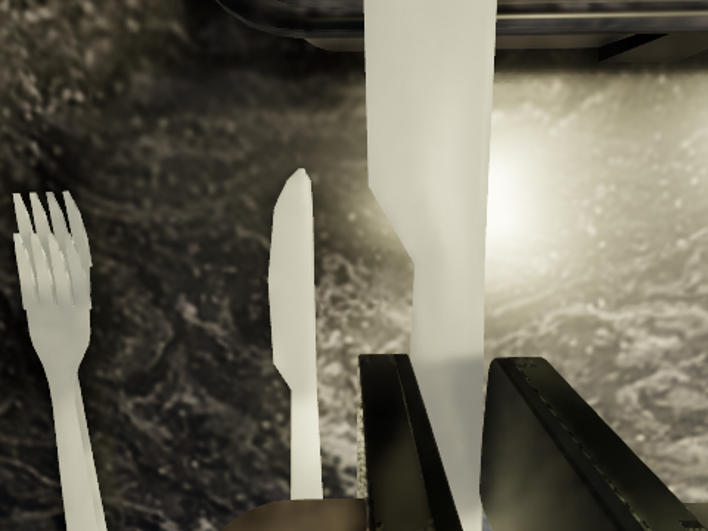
Q: Is it the case that point 578,500 is closer to the camera than the disposable fork at 56,342? (yes/no)
A: Yes.
Q: Checking: how far is the disposable fork at 56,342 from point 250,95? In centimetres, please.
A: 10.7 centimeters.
Q: If I'm looking through this camera, how far away is point 241,230? In centimetres, please.
A: 18.9 centimeters.
